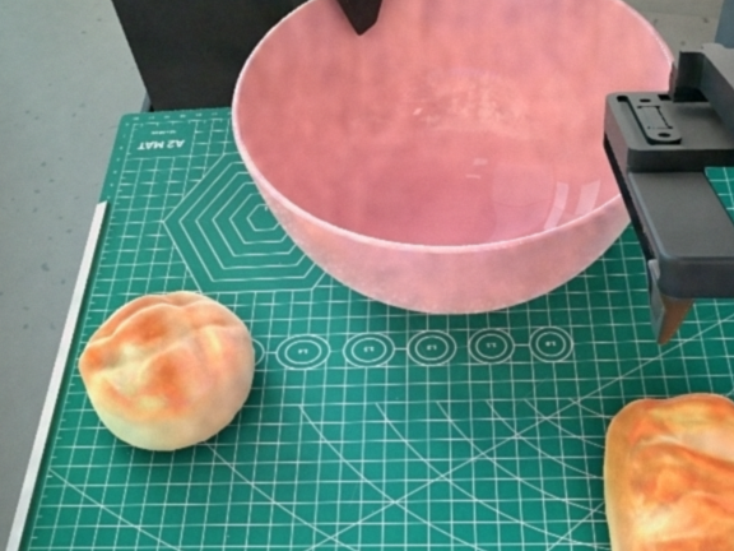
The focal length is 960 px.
Give me the range from the camera to the light brown bread at [151, 382]. It's roughly 42.3 centimeters from the lens.
Distance of the spot at [526, 299] from the lens? The camera is 42.2 centimeters from the spot at [526, 299].
How far away does the spot at [147, 180] sit from the point where this was shot? About 56.1 centimeters.
Along the camera's optical axis, how much farther is the spot at [544, 165] than the spot at [712, 217]? 28.1 centimeters farther.
I need to know which is nearer the camera, the spot at [644, 142] or the spot at [636, 352]. Going with the spot at [644, 142].
Find the depth of the spot at [7, 324]. It's roughly 144.2 centimeters from the lens.
